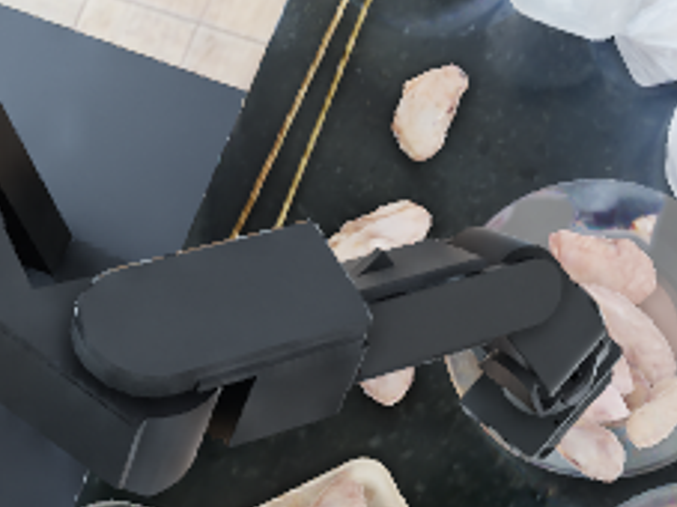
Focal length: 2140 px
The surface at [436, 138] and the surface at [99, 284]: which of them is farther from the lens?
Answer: surface at [436, 138]
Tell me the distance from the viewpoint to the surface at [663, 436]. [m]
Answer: 1.54
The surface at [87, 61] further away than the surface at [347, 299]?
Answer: Yes.
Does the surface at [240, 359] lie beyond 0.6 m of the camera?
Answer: Yes.
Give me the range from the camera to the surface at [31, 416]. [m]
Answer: 1.21
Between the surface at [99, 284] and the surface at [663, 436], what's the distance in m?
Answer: 0.52
